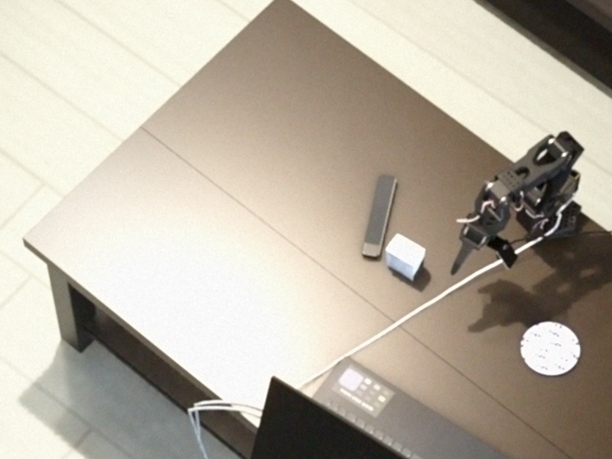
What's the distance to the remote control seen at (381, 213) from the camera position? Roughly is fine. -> 4.7 m
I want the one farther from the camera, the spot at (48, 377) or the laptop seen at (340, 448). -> the spot at (48, 377)
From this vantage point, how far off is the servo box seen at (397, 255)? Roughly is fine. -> 4.6 m
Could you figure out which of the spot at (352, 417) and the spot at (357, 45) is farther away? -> the spot at (357, 45)
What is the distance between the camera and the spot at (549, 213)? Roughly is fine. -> 4.6 m
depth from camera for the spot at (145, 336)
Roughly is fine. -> 4.6 m
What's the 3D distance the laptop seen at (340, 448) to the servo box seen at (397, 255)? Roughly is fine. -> 0.5 m
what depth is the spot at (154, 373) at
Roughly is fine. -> 4.9 m
